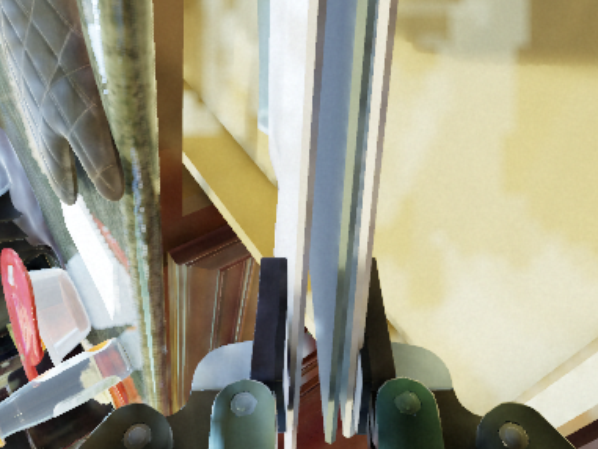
I'd like to know the distance between the clear bottle at 94,368 and the quilted oven mitt at 65,98. Give it in cm. Return JSON. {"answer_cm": 42.7}
What is the true 3D distance from the red lid at 25,314 to the surface at 374,60? Give it in cm. Return JSON. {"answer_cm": 88.2}
Please tell me the depth of the clear bottle at 94,368 as seen from the camera. Give it in cm. Return JSON. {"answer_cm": 66.5}
which is deeper the quilted oven mitt at 65,98 or the red lid at 25,314
Return JSON. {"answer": "red lid"}
